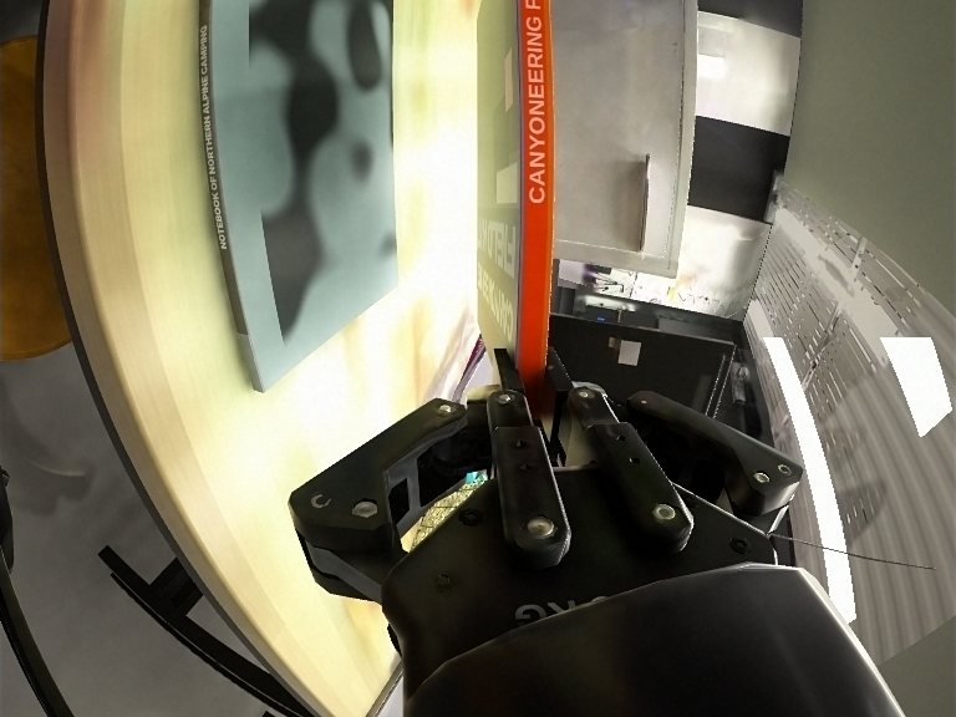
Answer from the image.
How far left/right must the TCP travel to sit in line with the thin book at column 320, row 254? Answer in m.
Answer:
Measured left/right from the fingertips, the thin book at column 320, row 254 sits 0.10 metres left.
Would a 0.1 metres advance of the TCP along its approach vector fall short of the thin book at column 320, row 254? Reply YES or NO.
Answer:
NO
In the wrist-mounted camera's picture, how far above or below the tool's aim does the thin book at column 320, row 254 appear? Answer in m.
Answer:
To bring the jaws onto the thin book at column 320, row 254 vertically in the wrist view, the gripper should travel 0.04 metres up.
